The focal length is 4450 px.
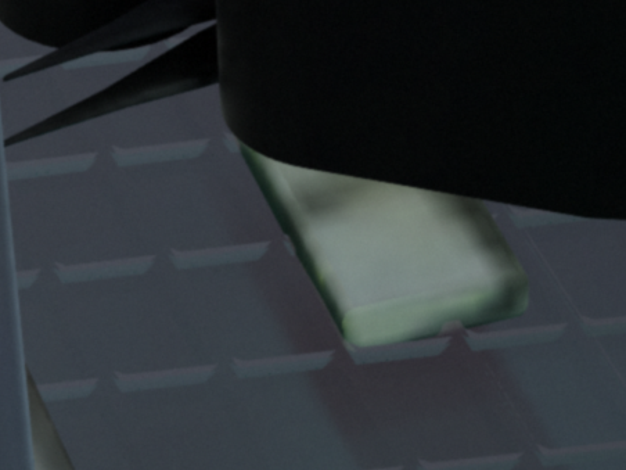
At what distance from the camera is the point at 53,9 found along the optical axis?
46.9 centimetres

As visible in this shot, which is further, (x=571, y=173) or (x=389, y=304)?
(x=389, y=304)

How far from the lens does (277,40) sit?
0.446m

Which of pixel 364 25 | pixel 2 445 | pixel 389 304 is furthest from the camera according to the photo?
pixel 389 304

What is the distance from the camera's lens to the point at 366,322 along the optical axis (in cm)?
69.1

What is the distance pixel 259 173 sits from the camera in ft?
2.376

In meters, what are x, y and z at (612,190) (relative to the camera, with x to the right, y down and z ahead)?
(0.030, -0.004, 0.443)

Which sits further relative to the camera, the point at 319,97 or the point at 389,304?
the point at 389,304

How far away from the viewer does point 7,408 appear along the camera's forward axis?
0.287 m

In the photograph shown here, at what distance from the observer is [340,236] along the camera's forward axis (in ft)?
2.313

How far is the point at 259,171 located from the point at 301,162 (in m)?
0.270

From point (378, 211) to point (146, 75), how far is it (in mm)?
246

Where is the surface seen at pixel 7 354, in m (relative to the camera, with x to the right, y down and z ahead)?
(-0.020, 0.008, 0.285)

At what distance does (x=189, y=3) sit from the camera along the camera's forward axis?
46.3cm

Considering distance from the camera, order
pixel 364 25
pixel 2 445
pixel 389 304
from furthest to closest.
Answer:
pixel 389 304
pixel 364 25
pixel 2 445

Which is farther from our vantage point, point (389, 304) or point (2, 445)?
point (389, 304)

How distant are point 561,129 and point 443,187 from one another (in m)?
0.016

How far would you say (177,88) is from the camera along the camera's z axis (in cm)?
46.4

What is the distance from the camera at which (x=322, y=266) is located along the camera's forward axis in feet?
2.296

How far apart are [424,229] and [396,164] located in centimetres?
25.6

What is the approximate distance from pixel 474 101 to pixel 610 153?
14 mm

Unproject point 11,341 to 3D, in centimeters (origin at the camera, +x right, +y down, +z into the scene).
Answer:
(-1.9, 0.7, 28.5)
